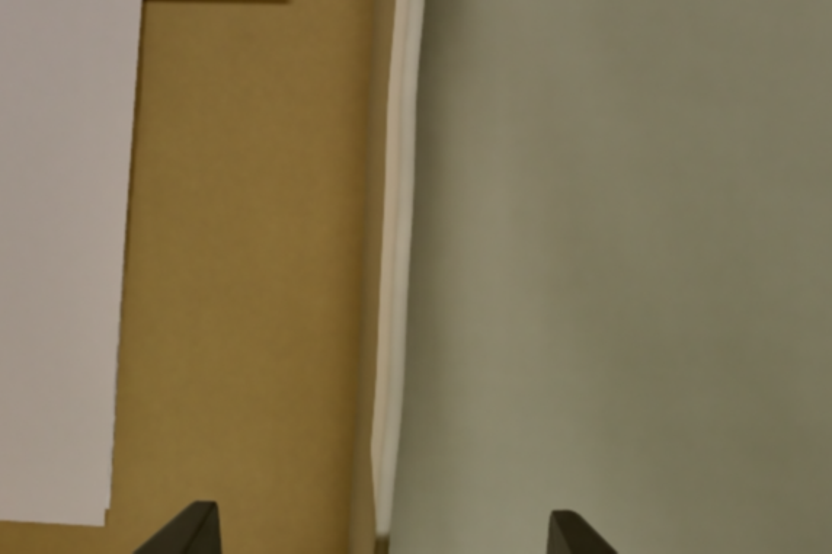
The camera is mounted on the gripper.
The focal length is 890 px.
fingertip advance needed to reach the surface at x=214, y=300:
8 centimeters
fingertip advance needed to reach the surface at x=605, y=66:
11 centimeters
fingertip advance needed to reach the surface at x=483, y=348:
8 centimeters
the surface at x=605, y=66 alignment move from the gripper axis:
5 centimeters right and 3 centimeters up
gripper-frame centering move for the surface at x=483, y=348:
2 centimeters right and 2 centimeters down
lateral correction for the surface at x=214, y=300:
4 centimeters left
